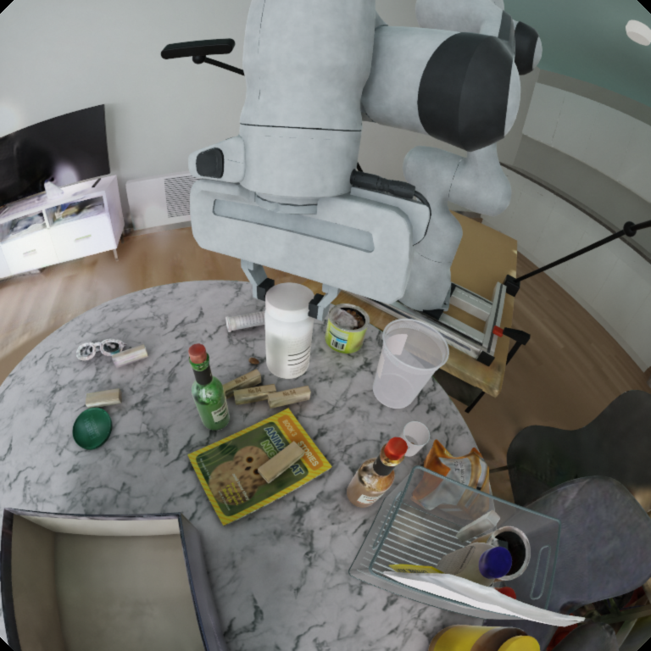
the translucent bucket at (397, 362) maximum length	6.4 inches
the green round lid at (97, 426) camera distance	16.7 inches
the book at (249, 493) / the green bottle at (214, 407) distance	5.5 inches
